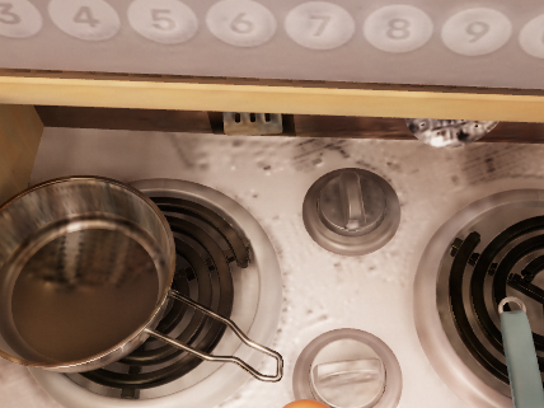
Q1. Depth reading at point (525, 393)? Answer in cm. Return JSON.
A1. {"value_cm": 35.8}

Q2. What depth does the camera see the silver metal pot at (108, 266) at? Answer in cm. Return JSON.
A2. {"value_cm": 41.3}

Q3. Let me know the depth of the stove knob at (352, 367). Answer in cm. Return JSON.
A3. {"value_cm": 37.6}

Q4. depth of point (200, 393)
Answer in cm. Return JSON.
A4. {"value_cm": 38.6}

